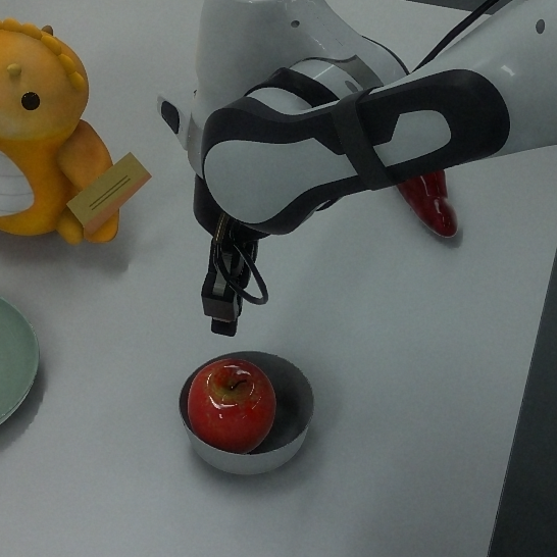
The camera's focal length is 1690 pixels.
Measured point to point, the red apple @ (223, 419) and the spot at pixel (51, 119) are 1 foot apart.
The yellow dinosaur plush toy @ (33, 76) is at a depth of 5 feet.
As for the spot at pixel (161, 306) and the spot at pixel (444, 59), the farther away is the spot at pixel (161, 306).
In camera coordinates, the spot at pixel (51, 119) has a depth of 5 feet.
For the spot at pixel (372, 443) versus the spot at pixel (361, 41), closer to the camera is the spot at pixel (361, 41).
